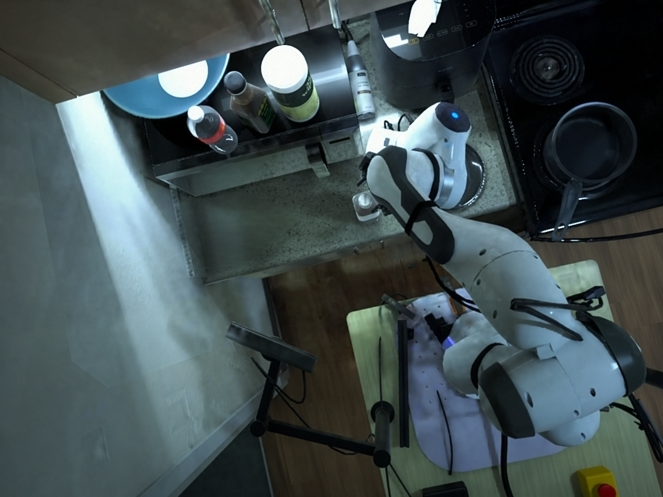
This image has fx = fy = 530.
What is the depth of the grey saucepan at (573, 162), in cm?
128.5
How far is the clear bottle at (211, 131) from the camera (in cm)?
107.8
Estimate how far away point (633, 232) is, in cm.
218.6
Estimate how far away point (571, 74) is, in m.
1.343
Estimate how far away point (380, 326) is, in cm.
144.8
